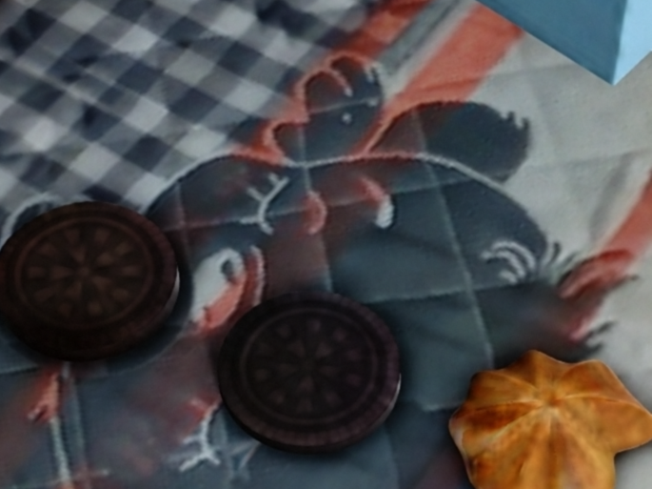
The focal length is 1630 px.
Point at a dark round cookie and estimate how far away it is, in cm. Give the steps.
Pixel: (318, 398)
Edge pixels: (217, 372), (400, 372)
Span in the image = 400 - 217 = 183 px
True span ≈ 4.5 cm
Distance = focal length × true span / span in the image = 1630 × 4.5 / 183 = 40.1 cm
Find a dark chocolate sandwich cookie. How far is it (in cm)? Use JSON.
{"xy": [83, 270], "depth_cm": 41.6}
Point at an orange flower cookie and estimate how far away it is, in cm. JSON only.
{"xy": [510, 435], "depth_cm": 37.8}
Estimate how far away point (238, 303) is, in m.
0.41
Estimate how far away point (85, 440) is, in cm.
39.5
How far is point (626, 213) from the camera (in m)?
0.43
